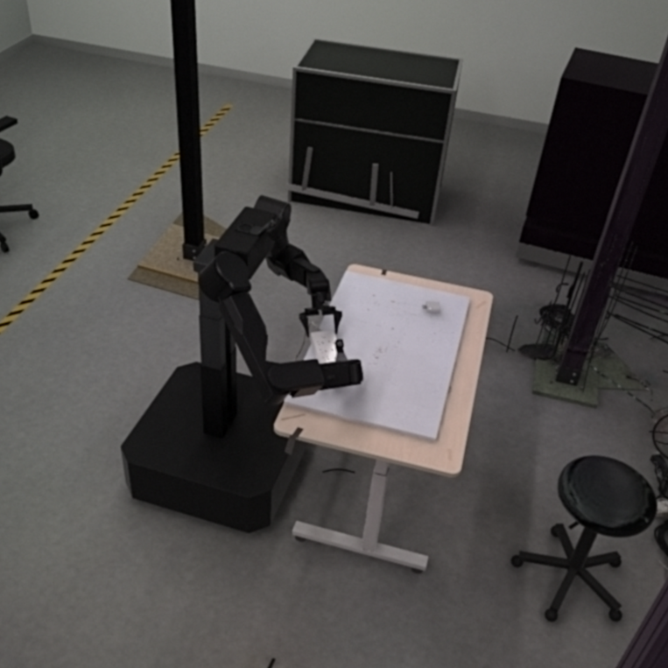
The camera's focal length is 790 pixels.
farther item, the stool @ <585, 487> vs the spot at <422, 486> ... the spot at <422, 486>
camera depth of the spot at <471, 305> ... 307 cm
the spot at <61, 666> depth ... 257 cm
